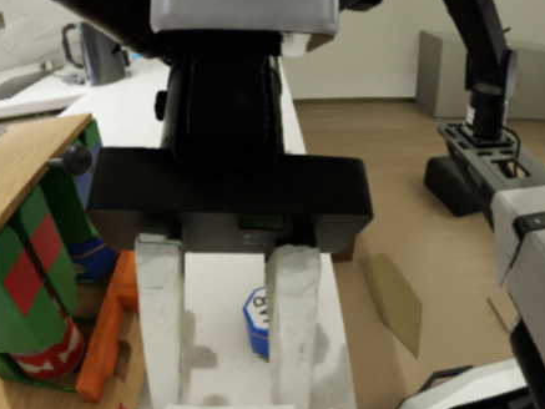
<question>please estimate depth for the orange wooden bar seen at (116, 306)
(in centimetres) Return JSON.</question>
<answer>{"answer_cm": 25.0}</answer>
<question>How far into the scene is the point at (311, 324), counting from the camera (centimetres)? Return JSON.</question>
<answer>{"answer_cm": 12.7}</answer>
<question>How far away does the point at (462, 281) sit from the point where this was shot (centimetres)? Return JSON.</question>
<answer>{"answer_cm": 143.1}</answer>
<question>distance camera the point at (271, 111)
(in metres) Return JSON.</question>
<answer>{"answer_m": 0.137}</answer>
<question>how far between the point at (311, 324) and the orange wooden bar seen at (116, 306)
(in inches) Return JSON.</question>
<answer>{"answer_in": 7.1}</answer>
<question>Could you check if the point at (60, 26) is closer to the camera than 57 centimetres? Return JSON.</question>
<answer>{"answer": false}</answer>
